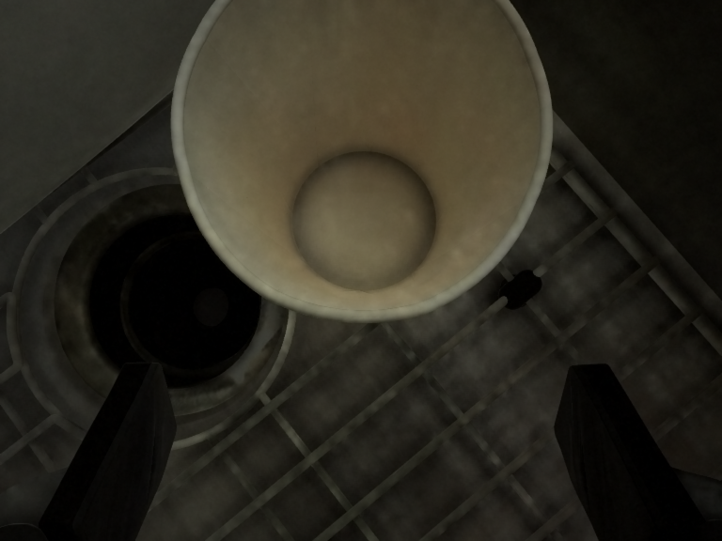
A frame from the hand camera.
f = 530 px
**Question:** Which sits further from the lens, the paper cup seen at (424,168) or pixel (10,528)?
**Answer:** The paper cup seen at (424,168)

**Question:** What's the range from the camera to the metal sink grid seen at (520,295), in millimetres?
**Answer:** About 221 millimetres

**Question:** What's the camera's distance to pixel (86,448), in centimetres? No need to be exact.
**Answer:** About 9 centimetres

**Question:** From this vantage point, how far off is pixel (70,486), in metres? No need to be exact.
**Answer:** About 0.08 metres

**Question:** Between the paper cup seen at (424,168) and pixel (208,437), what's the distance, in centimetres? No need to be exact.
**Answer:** About 14 centimetres

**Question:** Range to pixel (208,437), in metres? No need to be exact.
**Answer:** About 0.22 metres

